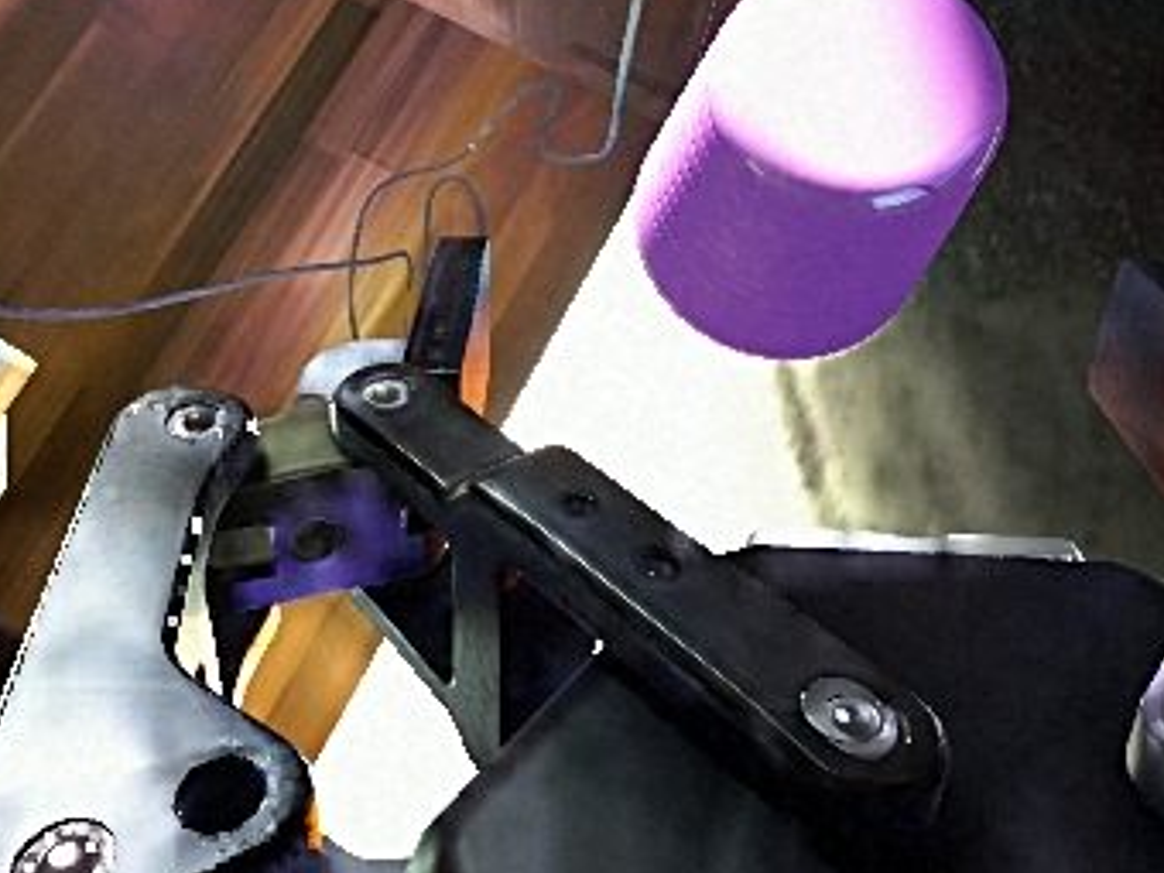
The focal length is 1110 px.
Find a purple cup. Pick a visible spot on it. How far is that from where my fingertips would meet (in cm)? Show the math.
Where the fingertips would meet: at (773, 282), depth ≈ 17.1 cm
Purple cup: at (754, 193), depth ≈ 21.6 cm
Ahead = object depth - fingertip depth = 21.6 - 17.1 = 4.5 cm
Right of the fingertips ≈ 0.7 cm
Down from the fingertips ≈ -1.7 cm
Total distance = sqrt(ahead^2 + right^2 + down^2) = sqrt(4.5^2 + 0.7^2 + (-1.7)^2) = 4.9 cm
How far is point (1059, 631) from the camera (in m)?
0.089
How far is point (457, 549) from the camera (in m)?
0.099
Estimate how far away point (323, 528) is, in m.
0.119
